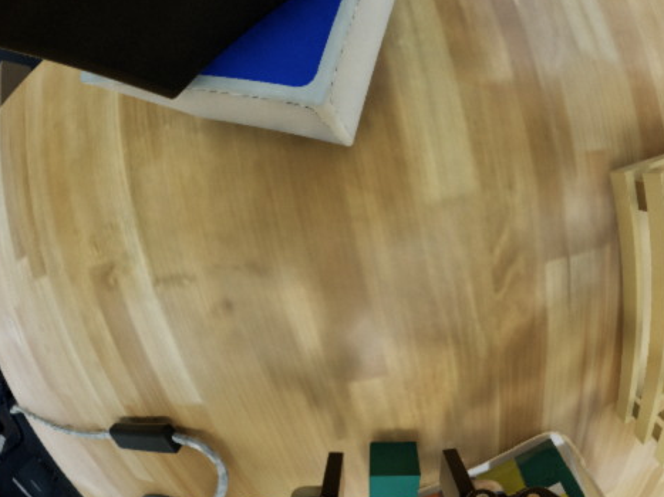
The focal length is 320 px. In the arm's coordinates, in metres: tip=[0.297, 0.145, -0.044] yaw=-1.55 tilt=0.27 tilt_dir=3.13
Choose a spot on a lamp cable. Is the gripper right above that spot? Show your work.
Lamp cable: pixel (145, 442)
Going straight down, the gripper lands at: (391, 438)
Gap right in the picture ≈ -0.155 m
Gap up in the picture ≈ -0.021 m
Picture right, in the arm's axes = (cos(yaw), sin(yaw)) = (cos(-1.55), sin(-1.55)) = (0.021, -1.000)
Picture up, in the arm's axes = (-sin(yaw), cos(yaw)) = (1.000, 0.021)
Move = gap right × picture right + gap up × picture up = -0.155 × (0.021, -1.000) + (-0.021) × (1.000, 0.021) = (-0.024, 0.155) m
Goal = tip + move = (0.297, 0.145) + (-0.024, 0.155) = (0.273, 0.300) m
Length of the move = √((-0.024)² + 0.155²) = 0.157 m
Lined up (within 0.02 m)? 0.157 ≥ 0.02, so no
